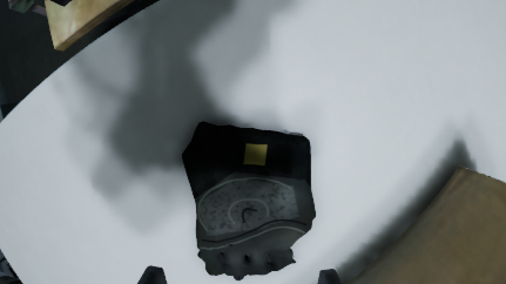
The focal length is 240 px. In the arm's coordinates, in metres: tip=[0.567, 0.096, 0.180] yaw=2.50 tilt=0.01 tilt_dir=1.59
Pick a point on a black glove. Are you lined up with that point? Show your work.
Black glove: at (241, 220)
Where the gripper would land: (245, 197)
Offset right in the picture ≈ -0.004 m
Offset up in the picture ≈ -0.023 m
Picture right, in the arm's axes = (cos(yaw), sin(yaw)) = (cos(2.50), sin(2.50)) = (-0.801, 0.598)
Picture up, in the arm's axes = (-sin(yaw), cos(yaw)) = (-0.598, -0.801)
Move = offset right × picture right + offset up × picture up = -0.004 × (-0.801, 0.598) + (-0.023) × (-0.598, -0.801) = (0.017, 0.016) m
Target = tip + move = (0.567, 0.096) + (0.017, 0.016) = (0.584, 0.112) m
Distance to move = √(0.017² + 0.016²) = 0.023 m
Lined up (within 0.02 m)? 0.023 ≥ 0.02, so no
